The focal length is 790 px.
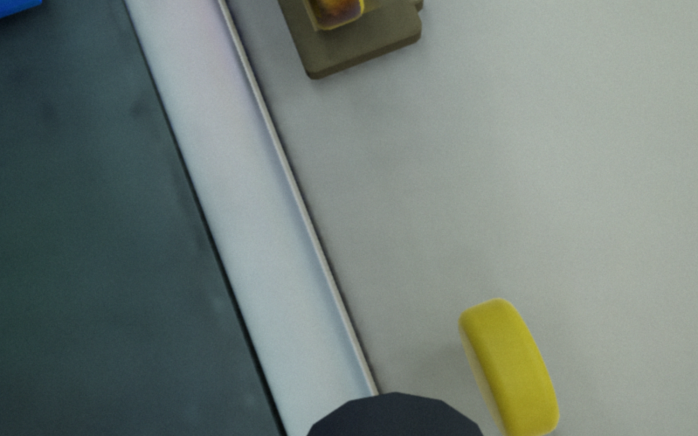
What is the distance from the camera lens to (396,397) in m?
0.084

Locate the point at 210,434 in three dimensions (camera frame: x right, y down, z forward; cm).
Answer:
(-3.2, 5.0, 18.4)

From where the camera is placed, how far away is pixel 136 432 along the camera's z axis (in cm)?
18.5

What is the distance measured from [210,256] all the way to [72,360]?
4.0cm

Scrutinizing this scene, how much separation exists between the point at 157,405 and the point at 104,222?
45 mm

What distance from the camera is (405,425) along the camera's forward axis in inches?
3.18

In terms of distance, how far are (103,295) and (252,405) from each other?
0.142ft

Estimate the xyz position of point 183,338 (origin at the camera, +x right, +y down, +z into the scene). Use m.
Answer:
(-0.038, 0.028, 0.187)

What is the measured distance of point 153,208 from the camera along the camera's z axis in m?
0.191

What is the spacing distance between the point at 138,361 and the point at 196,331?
1.5 centimetres

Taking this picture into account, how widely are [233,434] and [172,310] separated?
1.26 inches

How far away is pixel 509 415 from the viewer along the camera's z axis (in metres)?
0.207

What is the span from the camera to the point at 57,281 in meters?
0.189

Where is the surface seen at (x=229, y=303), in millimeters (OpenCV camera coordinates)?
(-28, 20, 188)

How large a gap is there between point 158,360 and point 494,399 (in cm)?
8.7

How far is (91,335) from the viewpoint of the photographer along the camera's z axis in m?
0.188

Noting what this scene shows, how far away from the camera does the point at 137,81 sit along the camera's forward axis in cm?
19.4

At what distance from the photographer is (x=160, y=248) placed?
189 mm
